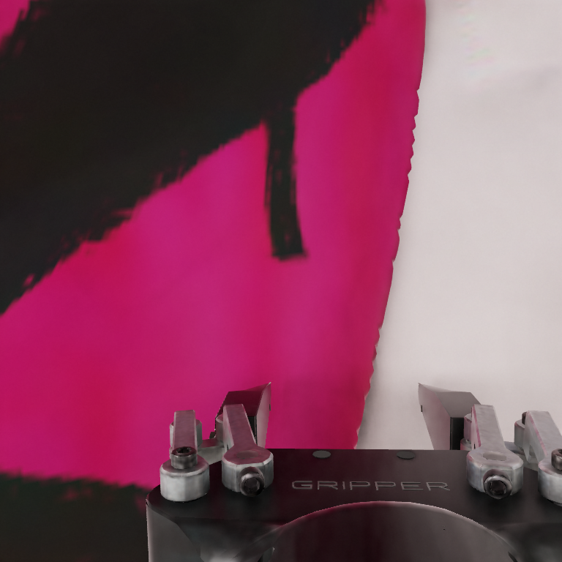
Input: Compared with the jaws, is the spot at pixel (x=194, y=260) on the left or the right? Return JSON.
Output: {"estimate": "left"}
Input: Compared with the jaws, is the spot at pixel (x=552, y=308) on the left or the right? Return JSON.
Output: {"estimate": "right"}
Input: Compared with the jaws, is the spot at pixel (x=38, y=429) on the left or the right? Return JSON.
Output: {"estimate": "left"}
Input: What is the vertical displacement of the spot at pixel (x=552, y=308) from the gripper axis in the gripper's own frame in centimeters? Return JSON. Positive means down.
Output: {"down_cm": -3}
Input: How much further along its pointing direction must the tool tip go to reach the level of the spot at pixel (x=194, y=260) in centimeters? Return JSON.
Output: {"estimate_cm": 4}
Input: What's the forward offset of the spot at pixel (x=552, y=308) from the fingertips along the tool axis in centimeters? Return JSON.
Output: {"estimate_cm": 4}
